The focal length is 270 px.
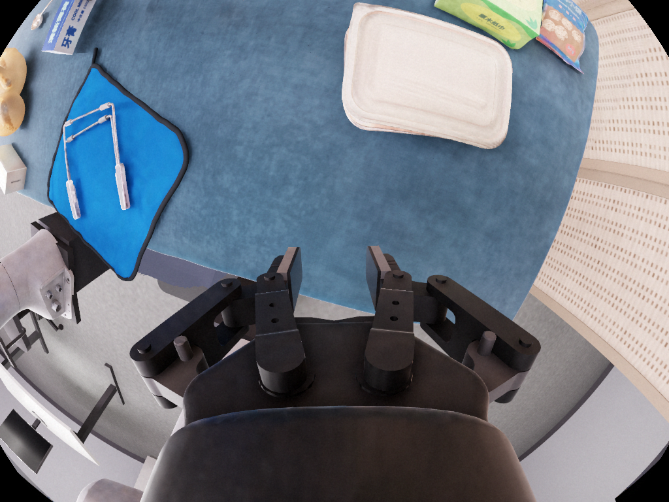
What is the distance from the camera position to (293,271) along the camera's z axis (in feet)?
0.42

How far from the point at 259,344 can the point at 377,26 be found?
0.28 m

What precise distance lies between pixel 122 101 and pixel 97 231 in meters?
0.23

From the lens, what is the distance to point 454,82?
0.21m

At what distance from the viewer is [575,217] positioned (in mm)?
619

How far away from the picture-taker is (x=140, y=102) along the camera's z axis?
0.27 m

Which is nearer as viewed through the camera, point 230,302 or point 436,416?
point 436,416

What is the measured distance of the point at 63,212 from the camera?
317 millimetres

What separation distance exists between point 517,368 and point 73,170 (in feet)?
1.97

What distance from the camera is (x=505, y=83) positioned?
21.0 cm

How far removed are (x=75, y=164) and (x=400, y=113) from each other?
52.5 cm

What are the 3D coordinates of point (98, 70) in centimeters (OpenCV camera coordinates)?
(-38.5, -29.3, 23.7)

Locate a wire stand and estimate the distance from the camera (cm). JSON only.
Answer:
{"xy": [125, 203], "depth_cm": 30.9}

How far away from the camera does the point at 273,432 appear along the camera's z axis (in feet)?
0.08

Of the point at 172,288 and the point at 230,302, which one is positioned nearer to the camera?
the point at 230,302

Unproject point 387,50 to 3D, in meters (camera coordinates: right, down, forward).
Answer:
(0.052, -0.195, 0.205)

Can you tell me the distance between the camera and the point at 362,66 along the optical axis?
21.4 centimetres

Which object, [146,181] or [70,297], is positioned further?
[70,297]
